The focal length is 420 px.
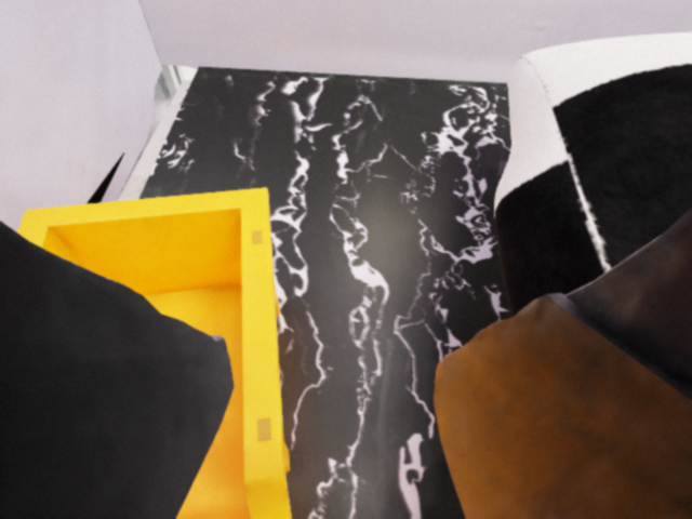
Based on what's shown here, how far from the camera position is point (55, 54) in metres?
0.30

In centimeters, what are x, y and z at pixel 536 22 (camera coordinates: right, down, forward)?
(17.5, -21.8, 38.3)

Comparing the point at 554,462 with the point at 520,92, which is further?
the point at 520,92

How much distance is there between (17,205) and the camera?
276 millimetres

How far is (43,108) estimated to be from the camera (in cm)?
29.3

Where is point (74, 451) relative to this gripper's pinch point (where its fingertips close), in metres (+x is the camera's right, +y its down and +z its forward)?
(-0.026, 0.002, -0.046)

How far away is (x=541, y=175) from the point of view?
0.17m

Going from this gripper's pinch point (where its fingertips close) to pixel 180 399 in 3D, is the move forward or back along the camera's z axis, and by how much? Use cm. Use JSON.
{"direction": "back", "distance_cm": 2.2}

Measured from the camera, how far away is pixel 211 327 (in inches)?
10.10

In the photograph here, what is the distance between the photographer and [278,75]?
40.8cm

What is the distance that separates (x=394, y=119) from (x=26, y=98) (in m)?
0.27

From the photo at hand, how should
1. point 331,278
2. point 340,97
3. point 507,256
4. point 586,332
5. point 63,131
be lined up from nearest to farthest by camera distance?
point 586,332 → point 507,256 → point 331,278 → point 63,131 → point 340,97

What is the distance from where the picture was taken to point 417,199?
32.2 centimetres

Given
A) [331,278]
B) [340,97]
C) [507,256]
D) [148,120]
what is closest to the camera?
[507,256]

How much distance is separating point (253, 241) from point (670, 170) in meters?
0.17

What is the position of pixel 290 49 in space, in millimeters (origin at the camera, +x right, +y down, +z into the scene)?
(-56, -212, 420)

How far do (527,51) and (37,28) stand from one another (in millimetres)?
405

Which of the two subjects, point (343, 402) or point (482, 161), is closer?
point (343, 402)

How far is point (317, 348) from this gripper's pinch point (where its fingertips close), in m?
0.17

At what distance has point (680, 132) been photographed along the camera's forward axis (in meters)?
0.15

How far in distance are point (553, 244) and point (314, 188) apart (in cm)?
20.8

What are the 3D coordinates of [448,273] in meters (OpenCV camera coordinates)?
(0.070, 0.009, 0.285)

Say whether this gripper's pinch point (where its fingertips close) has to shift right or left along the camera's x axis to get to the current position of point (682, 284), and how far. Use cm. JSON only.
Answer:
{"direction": "right", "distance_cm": 2.7}

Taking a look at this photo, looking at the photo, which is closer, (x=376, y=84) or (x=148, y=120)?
(x=376, y=84)

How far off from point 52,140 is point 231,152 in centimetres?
12.6

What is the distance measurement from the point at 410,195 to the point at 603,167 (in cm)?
17.6

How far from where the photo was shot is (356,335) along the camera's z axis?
25.8 cm
